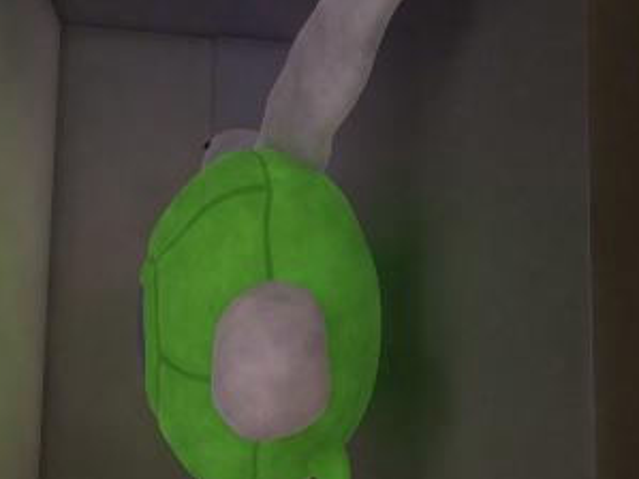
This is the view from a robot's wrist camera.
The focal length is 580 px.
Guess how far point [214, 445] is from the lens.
8.1 inches.
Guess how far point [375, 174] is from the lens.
11.1 inches.
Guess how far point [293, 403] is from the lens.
6.5 inches.
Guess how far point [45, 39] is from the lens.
14.8 inches.
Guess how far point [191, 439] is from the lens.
8.3 inches.
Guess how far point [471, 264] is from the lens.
7.3 inches.
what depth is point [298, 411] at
6.5 inches.
